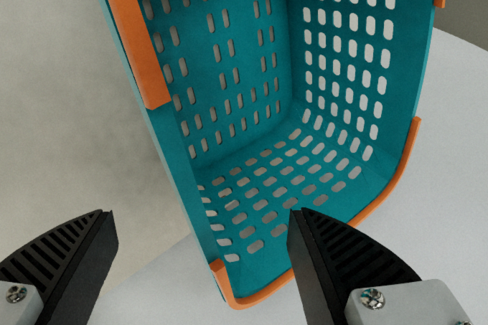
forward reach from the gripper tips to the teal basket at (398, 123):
178 millimetres
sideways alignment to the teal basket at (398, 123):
right 203 millimetres
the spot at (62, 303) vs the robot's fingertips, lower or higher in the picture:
lower
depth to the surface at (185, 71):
274 millimetres
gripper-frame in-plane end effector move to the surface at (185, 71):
left 28 millimetres; up 60 millimetres
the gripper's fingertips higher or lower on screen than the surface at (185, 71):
lower
